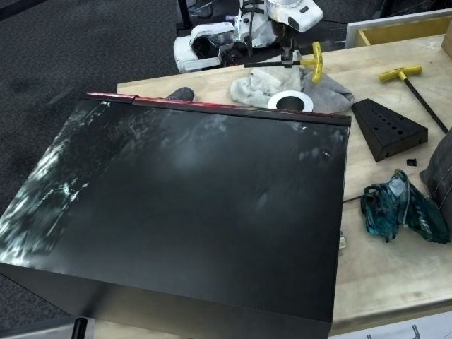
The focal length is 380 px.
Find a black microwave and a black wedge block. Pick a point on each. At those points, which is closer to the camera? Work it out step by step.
Black microwave: at (185, 219), depth ~ 51.5 cm
Black wedge block: at (387, 135), depth ~ 90.9 cm
Depths: 51.5 < 90.9
Closer to the camera: black microwave
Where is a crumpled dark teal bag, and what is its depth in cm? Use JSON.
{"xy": [389, 214], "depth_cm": 78.9}
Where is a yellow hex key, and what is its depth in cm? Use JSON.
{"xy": [395, 73], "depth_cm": 109.2}
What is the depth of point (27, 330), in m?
1.547
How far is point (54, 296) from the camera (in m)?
0.605
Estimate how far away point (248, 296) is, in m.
0.448
